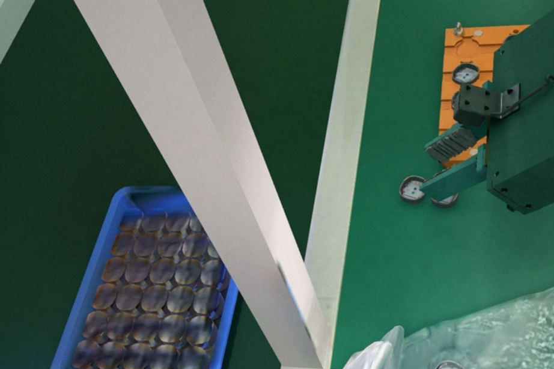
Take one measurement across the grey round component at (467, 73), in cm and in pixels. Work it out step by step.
Actual span ≈ 2.8 cm
Opposite edges: (451, 73), (479, 73)
Apparent span = 479 − 451 = 28 px
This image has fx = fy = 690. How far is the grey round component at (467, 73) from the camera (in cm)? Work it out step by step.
Distance = focal length × actual span / apparent span = 690 × 2.8 / 28 = 69.0 cm
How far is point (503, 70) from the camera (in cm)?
56.4
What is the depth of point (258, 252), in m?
0.42
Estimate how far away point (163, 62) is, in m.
0.30
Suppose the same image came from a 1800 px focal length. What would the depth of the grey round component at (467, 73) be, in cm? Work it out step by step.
Distance = focal length × actual span / apparent span = 1800 × 2.8 / 28 = 180.0 cm
